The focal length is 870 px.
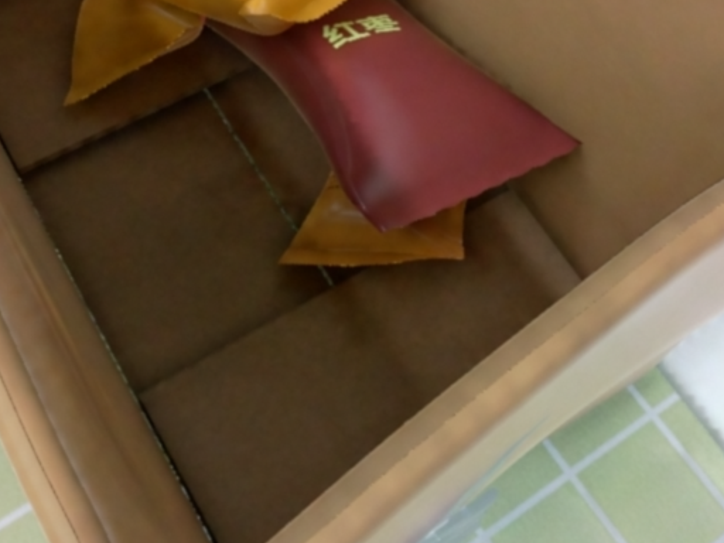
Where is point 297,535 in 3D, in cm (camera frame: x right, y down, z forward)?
(-0.9, 3.7, 12.3)

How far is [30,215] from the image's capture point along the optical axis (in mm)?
306

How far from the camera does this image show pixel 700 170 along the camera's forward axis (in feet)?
0.814

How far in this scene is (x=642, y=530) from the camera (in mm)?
309

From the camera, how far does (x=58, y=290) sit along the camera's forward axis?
0.267 m

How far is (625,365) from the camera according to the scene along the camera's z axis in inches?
7.45

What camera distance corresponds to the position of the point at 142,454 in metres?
0.248

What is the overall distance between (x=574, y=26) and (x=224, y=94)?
152 mm

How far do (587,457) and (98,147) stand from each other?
22.0 centimetres

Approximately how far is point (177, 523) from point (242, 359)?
3.29 inches

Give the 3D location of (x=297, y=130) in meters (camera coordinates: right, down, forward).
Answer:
(-0.026, -0.057, 0.353)

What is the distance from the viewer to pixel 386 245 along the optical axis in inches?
12.12

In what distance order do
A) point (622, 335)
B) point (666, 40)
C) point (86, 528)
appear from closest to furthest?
point (86, 528) < point (622, 335) < point (666, 40)

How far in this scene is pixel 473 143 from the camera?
29.0 centimetres

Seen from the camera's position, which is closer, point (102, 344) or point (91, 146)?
point (102, 344)

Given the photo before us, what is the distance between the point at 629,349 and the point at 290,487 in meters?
0.153

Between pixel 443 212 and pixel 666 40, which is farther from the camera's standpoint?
pixel 443 212
